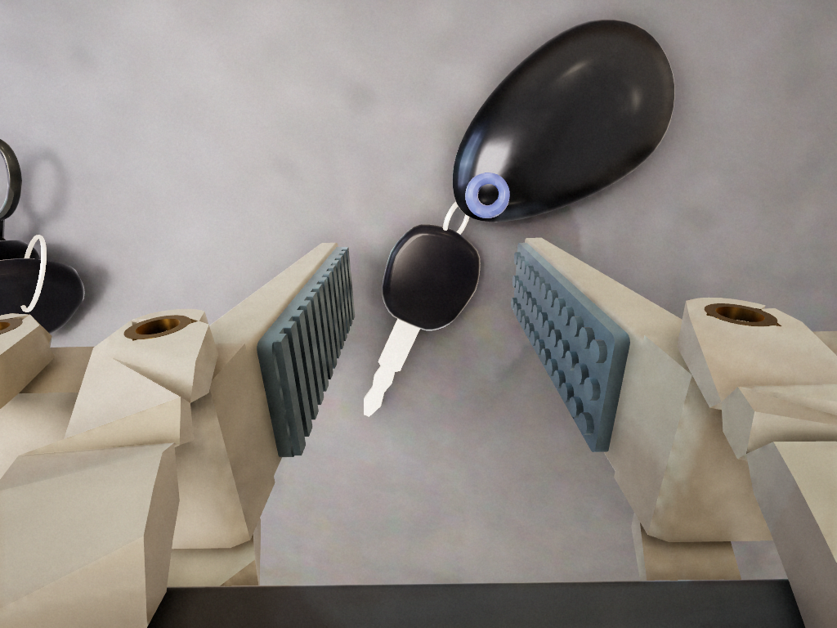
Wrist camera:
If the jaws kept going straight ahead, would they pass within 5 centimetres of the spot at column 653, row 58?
No.
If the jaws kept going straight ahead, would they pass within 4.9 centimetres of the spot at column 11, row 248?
No.
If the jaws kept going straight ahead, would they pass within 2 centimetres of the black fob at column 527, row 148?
No.
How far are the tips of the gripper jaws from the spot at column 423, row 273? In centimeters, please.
~1.3 centimetres.
